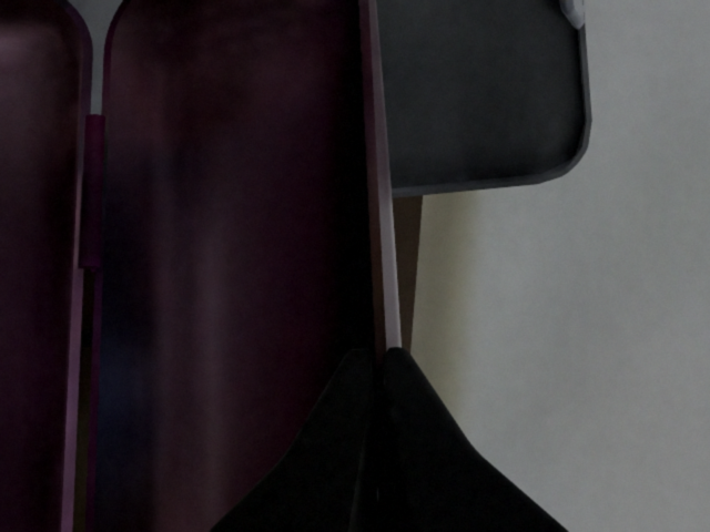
From the viewpoint of this photo, pixel (209,39) is 148 millimetres away.
The z-distance from the camera to pixel (316,180) is 137 millimetres.
From where the picture was taken, pixel (214,280) is about 142 millimetres away.
Pixel (550,54) sits 198 millimetres from the camera.
distance from pixel (34,118) to pixel (214,280) is roughly 48 millimetres
From the lens, pixel (340,409) is about 93 millimetres away.
The distance separating pixel (90,121) and pixel (340,409) is roughly 75 millimetres.
The z-distance from the camera to pixel (90,121) is 140 millimetres.
